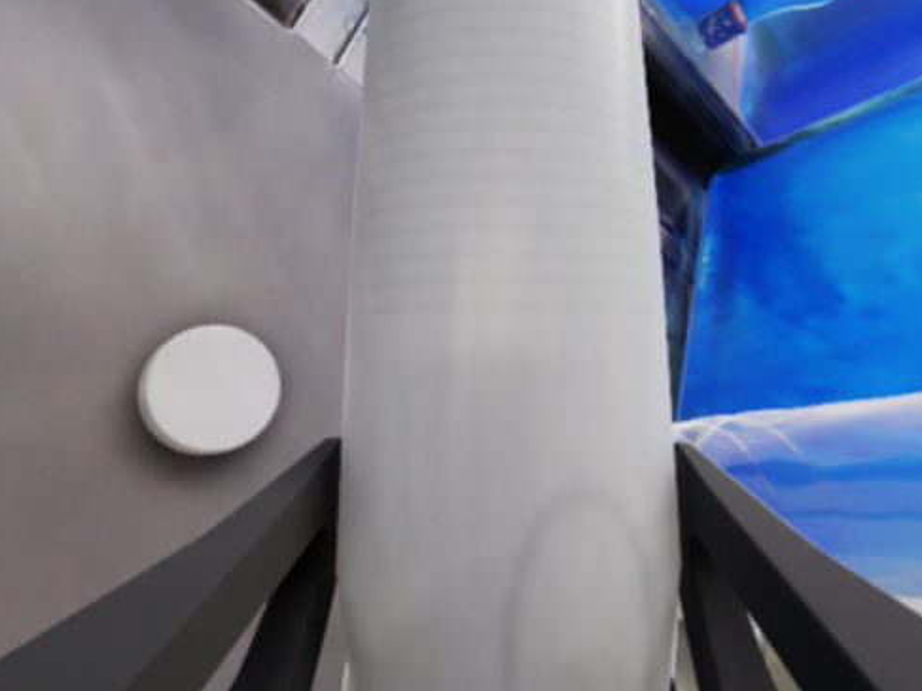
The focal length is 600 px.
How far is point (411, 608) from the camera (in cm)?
8.4
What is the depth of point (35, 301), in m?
0.196
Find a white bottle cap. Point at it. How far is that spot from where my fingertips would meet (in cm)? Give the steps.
Where the fingertips would meet: pixel (508, 466), depth ~ 10.8 cm
White bottle cap: pixel (231, 387), depth ~ 21.9 cm
Ahead = object depth - fingertip depth = 21.9 - 10.8 = 11.1 cm
Right of the fingertips ~ -10.0 cm
Down from the fingertips ~ 0.5 cm
Distance = sqrt(ahead**2 + right**2 + down**2) = sqrt(11.1**2 + (-10.0)**2 + 0.5**2) = 14.9 cm
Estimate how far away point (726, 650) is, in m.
0.086
